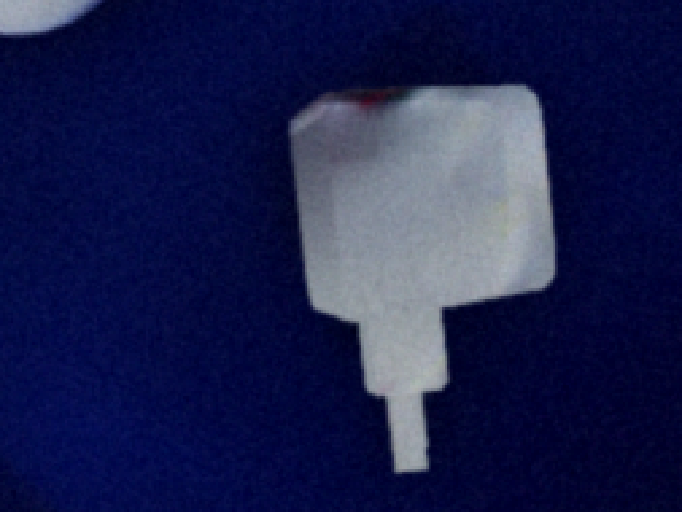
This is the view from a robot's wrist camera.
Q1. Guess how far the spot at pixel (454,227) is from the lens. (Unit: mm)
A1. approx. 116 millimeters

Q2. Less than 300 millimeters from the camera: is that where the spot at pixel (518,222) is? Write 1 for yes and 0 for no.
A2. 1

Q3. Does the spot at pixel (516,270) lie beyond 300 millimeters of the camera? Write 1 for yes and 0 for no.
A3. 0

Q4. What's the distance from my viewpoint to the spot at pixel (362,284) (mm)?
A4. approx. 118 millimeters

